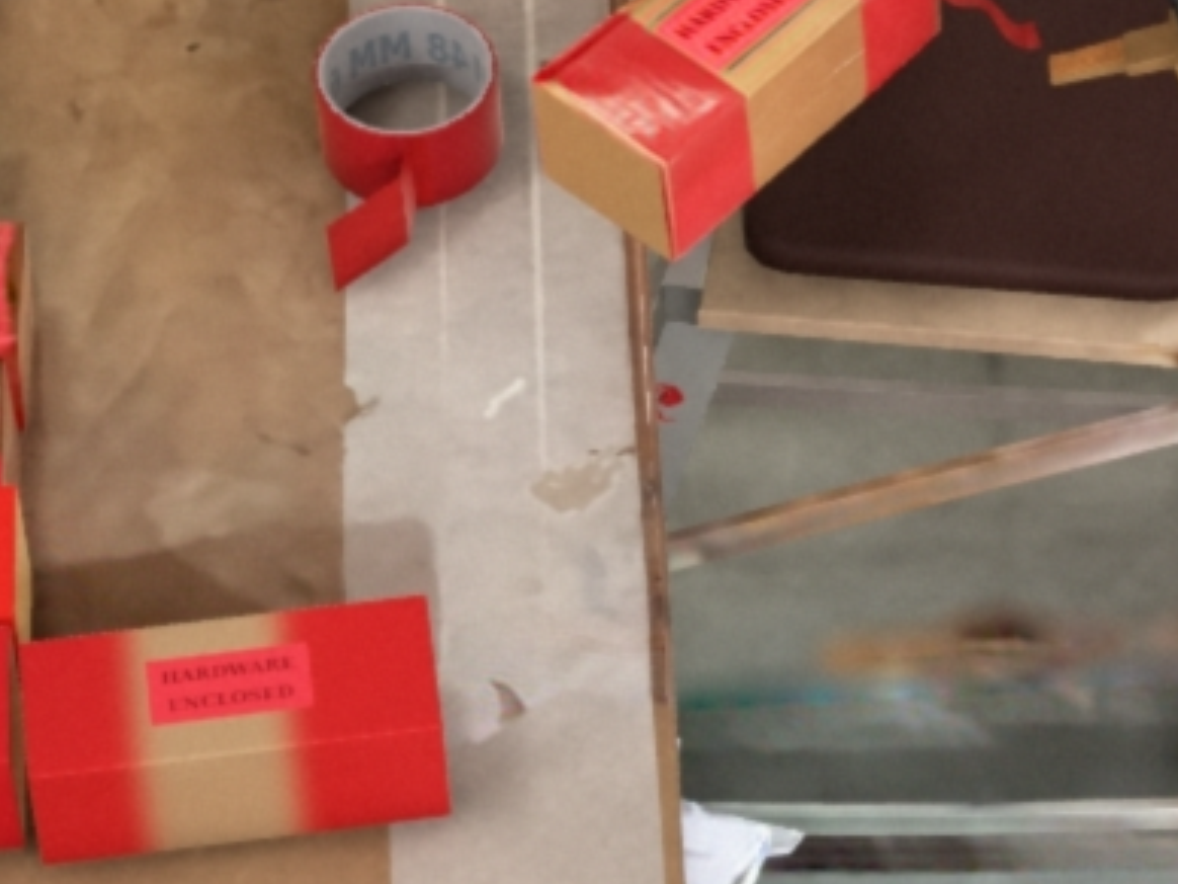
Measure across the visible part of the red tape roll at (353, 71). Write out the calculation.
True size: about 8.9 cm
Opposite edges: (322, 150), (503, 136)
Size in pixels = sqrt((503 - 322)^2 + (150 - 136)^2) = 182 px
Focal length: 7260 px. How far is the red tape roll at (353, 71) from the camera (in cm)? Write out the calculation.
Depth = focal length * true size / size in pixels = 7260 * 8.9 / 182 = 355.0 cm
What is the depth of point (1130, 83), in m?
4.058
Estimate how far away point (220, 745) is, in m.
3.283
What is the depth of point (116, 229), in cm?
357.7
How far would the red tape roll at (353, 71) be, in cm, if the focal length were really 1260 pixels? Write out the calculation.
Depth = focal length * true size / size in pixels = 1260 * 8.9 / 182 = 61.6 cm
